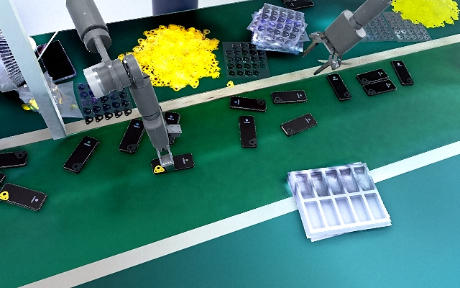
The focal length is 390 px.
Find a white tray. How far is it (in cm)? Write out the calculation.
Location: (346, 189)
Edge pixels: (297, 205), (378, 192)
Apparent size = sqrt((378 - 297)**2 + (205 - 192)**2) = 82 px
Actual size ~ 22.9 cm
Distance = focal length * actual size / apparent size = 390 * 22.9 / 82 = 108.9 cm
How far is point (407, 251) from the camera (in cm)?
101.3
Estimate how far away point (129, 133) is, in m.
1.11
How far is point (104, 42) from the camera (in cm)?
81.0
